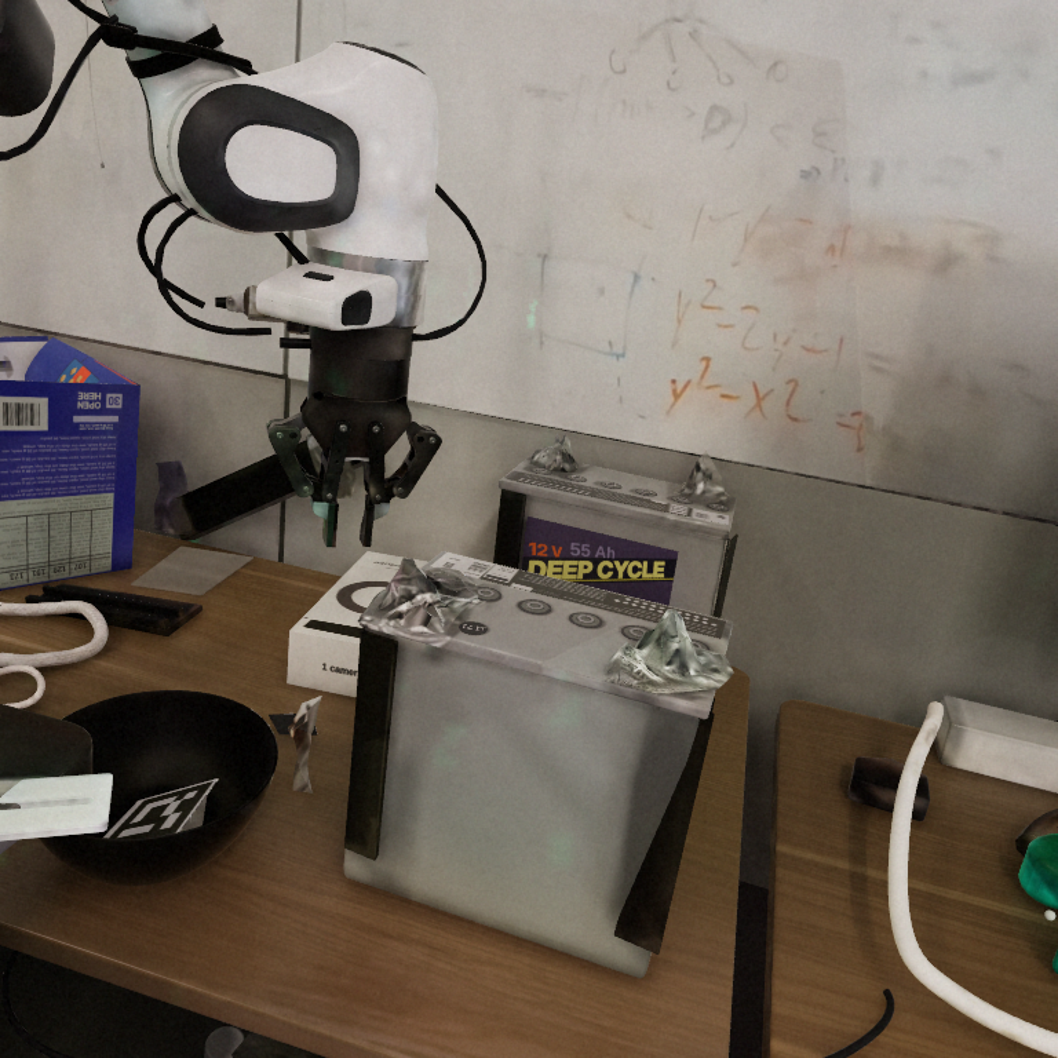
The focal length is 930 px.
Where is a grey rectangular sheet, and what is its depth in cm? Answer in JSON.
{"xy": [183, 568], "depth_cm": 111.9}
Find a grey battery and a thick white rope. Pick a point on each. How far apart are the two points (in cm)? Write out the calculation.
Grey battery: pixel (573, 794), depth ~ 58.2 cm
Thick white rope: pixel (65, 656), depth ~ 87.5 cm
Difference across the image ~ 46.7 cm
Depth difference = 87.5 - 58.2 = 29.3 cm
Total distance = sqrt(difference across the image**2 + depth difference**2) = sqrt(46.7**2 + 29.3**2) = 55.1 cm
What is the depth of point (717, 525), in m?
0.882
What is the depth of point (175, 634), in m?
0.966
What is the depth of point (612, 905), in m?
0.595
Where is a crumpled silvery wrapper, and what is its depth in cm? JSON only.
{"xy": [303, 721], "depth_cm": 77.5}
